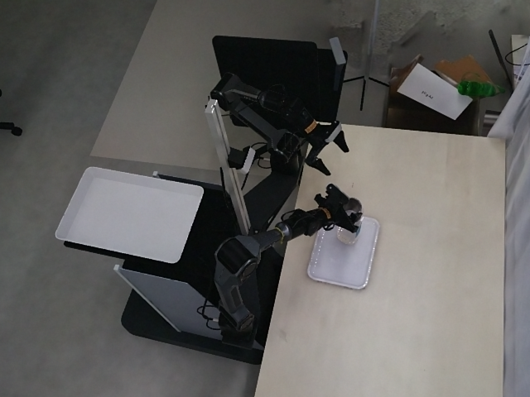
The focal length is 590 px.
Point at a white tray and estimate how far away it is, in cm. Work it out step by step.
Pixel: (355, 275)
Opposite edges: (314, 242), (373, 255)
Size in pixels = sqrt((373 - 314)^2 + (255 - 242)^2) = 60 px
Physical size: about 19.4 cm
Distance from the camera = focal length * physical size / size in pixels = 590 * 19.4 / 60 = 190.8 cm
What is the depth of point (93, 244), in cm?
203.6
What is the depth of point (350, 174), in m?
2.092
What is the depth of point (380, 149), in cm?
213.4
